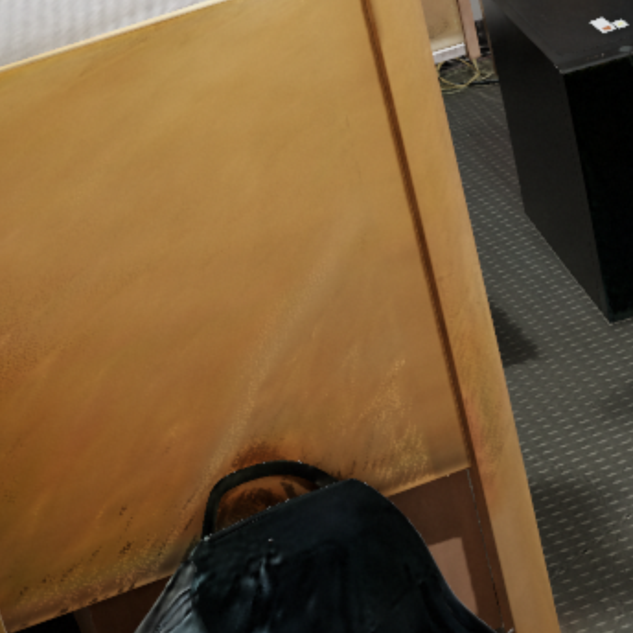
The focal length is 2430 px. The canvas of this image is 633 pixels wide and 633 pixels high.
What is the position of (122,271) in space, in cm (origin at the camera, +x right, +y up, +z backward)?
(-23.4, 5.5, -294.3)

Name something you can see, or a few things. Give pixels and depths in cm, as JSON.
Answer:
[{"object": "black backpack", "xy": [379, 608], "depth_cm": 310.0}]

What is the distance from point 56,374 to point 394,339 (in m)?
0.431

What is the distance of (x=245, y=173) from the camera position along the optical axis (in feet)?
9.645

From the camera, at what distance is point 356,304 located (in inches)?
119.77

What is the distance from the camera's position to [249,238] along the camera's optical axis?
2.972 meters

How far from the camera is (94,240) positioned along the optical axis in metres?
2.919

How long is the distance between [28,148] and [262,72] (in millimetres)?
292

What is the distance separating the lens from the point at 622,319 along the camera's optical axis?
4085 mm

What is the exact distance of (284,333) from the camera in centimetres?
303.0

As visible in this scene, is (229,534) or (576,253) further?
(576,253)

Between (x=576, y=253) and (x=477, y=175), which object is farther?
(x=477, y=175)

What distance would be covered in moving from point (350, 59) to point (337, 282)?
11.26 inches

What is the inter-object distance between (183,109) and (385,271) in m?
0.343

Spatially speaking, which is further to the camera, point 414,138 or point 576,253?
point 576,253

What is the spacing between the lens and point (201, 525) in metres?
3.096

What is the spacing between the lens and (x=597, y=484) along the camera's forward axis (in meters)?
3.634

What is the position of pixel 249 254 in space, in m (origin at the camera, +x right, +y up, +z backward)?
(-0.082, 0.076, -2.979)
